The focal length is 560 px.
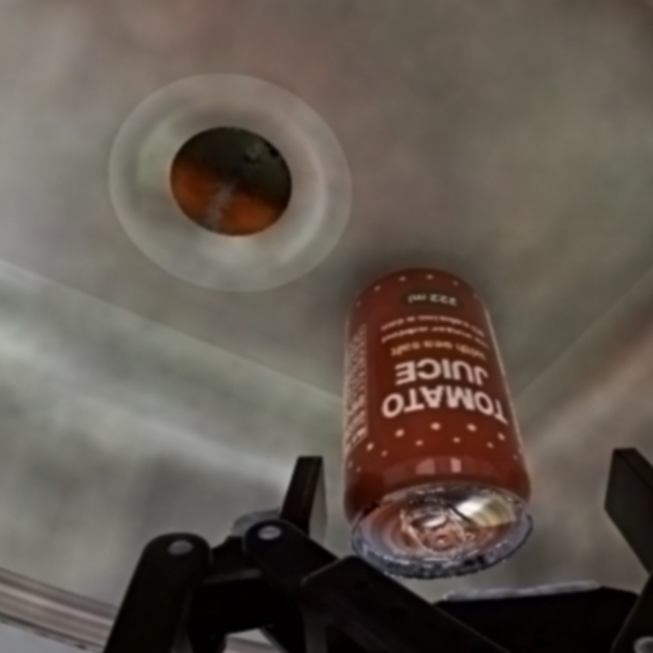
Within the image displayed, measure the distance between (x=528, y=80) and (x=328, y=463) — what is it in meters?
0.193

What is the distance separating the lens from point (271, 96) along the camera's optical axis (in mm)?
177

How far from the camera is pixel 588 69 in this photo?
159 mm

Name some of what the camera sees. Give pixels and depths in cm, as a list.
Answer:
- red can (456, 448): 14.0 cm

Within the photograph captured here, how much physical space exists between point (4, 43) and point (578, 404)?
0.283m

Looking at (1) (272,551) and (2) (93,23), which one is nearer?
(1) (272,551)

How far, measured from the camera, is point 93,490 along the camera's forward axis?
214mm

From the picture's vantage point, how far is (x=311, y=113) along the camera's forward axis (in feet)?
0.589

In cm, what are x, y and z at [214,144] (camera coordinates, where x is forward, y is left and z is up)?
(19.4, 4.1, 6.6)

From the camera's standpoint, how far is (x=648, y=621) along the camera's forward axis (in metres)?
0.067

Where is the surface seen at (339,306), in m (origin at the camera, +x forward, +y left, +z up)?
(0.229, -0.005, 0.008)

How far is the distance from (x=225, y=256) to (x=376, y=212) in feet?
0.204

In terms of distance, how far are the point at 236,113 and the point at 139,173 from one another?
0.141ft

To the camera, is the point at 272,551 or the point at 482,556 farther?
the point at 482,556

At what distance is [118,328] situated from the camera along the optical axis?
0.237 meters

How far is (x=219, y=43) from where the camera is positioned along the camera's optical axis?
164 millimetres

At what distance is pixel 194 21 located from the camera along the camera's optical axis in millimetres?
159

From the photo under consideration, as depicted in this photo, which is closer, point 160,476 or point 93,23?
point 93,23
